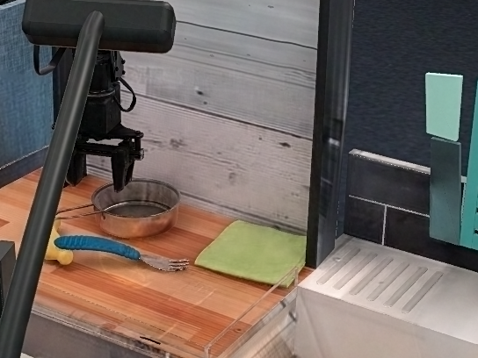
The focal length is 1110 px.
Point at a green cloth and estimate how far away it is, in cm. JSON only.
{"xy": [283, 250], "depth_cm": 116.8}
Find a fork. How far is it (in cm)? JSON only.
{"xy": [121, 247], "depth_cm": 112.6}
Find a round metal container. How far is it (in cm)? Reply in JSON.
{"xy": [127, 211], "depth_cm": 124.3}
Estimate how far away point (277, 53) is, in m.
1.14
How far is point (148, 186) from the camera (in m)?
1.26
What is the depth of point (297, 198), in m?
1.19
